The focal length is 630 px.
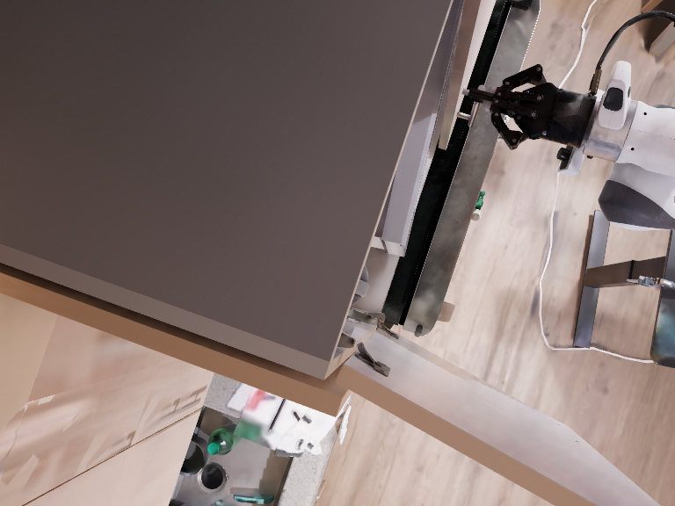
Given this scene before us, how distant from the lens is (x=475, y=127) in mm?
1310

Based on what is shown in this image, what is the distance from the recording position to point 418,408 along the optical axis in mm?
551

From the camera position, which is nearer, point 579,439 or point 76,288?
point 76,288

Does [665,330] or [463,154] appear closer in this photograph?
[463,154]

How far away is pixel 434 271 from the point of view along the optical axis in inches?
51.27

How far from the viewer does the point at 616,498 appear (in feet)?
2.04

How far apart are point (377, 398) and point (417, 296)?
0.76 meters

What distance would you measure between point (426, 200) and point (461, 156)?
0.382 feet

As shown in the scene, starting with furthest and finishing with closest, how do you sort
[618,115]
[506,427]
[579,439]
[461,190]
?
[461,190] > [579,439] > [618,115] > [506,427]

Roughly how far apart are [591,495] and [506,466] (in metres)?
0.09

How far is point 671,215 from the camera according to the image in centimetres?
93.9

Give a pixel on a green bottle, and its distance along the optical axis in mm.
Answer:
(218, 444), 2134 mm

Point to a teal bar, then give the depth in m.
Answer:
(259, 500), 2.241 m

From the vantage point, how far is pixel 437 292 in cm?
129.9

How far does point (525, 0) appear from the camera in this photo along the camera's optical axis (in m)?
1.30

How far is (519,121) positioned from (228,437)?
165.4 centimetres

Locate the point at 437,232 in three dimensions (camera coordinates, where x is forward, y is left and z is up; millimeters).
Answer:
(1306, -207, 43)

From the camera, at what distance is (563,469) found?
628 millimetres

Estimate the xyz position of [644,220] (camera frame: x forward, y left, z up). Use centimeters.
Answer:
(92.8, -45.3, 4.9)
